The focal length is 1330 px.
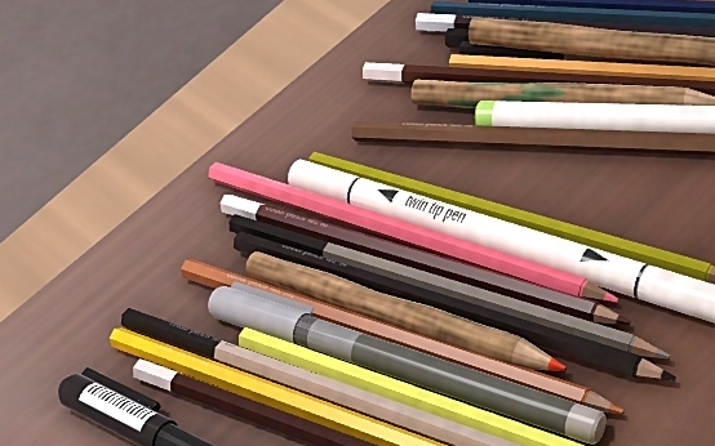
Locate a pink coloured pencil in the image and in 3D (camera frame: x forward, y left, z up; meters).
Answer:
(258,188), at (0.488, 0.036, 0.012)

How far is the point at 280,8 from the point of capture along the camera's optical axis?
99.2 cm

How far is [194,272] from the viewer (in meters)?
0.47

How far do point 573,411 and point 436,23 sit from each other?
0.19m

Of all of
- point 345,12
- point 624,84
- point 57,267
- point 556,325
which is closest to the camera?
point 556,325

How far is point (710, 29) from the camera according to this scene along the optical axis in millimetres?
484

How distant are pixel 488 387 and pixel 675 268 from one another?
72mm

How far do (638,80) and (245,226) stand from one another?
0.488 ft

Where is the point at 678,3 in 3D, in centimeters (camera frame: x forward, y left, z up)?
(49.7, -11.9, 8.1)

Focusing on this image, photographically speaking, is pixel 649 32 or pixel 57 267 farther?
pixel 57 267

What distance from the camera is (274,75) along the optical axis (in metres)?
0.95

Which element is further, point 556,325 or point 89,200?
point 89,200

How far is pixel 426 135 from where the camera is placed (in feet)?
1.59

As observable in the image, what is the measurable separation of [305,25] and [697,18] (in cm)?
51.6

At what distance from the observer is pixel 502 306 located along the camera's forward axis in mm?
424

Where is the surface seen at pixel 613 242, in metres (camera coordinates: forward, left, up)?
(0.430, -0.083, -0.006)

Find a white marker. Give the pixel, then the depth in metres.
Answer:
[480, 230], 0.443 metres

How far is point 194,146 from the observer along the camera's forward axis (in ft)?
3.03

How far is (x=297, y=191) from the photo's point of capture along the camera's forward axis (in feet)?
1.58
